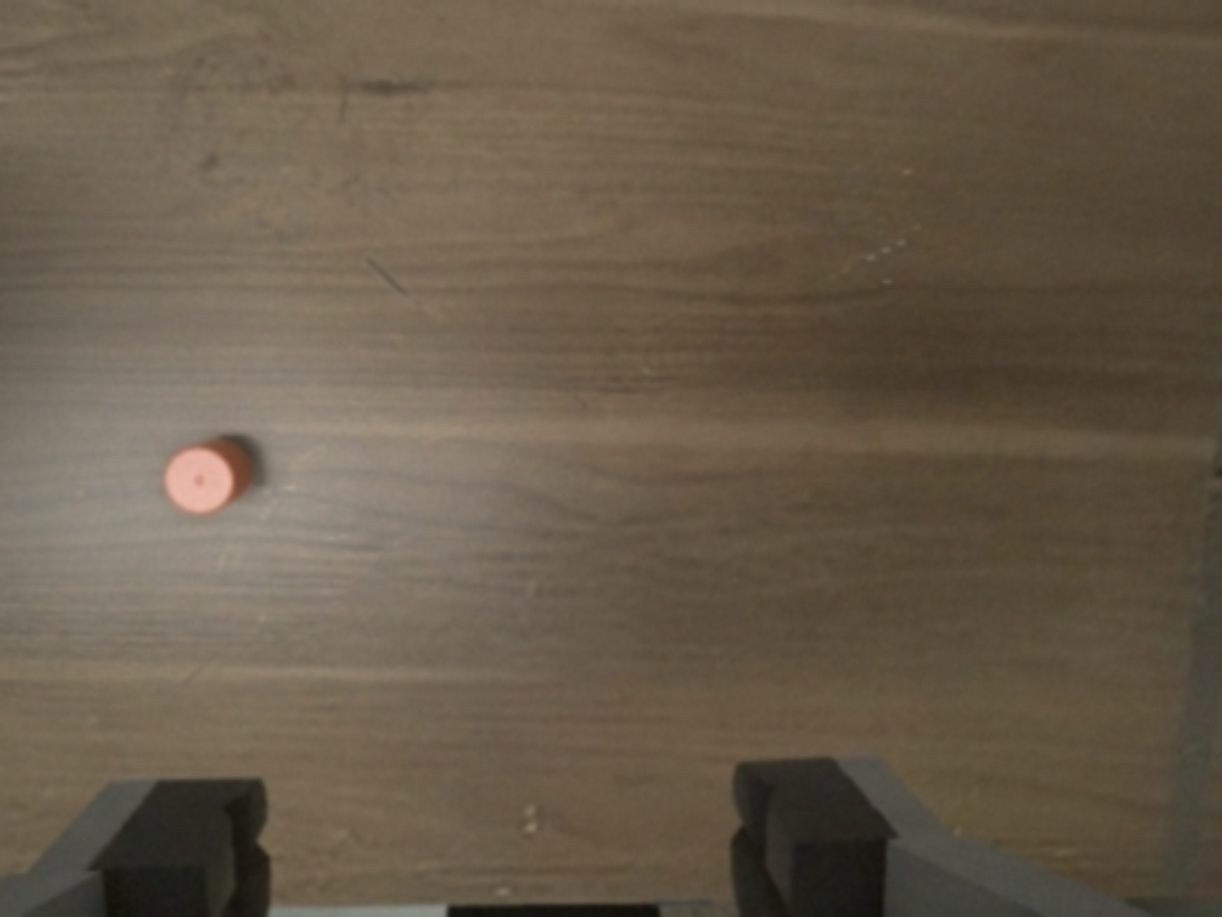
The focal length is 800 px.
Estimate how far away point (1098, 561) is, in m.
0.365
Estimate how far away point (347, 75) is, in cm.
31.5
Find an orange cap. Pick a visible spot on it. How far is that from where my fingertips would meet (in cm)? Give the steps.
Where the fingertips would meet: pixel (503, 822), depth ≈ 8.8 cm
Orange cap: pixel (230, 475), depth ≈ 30.9 cm
Ahead = object depth - fingertip depth = 30.9 - 8.8 = 22.1 cm
Right of the fingertips ≈ -11.5 cm
Down from the fingertips ≈ -3.3 cm
Straight-line distance = √(ahead² + right² + down²) = √(22.1² + (-11.5)² + (-3.3)²) = 25.1 cm
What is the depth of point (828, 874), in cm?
7.0
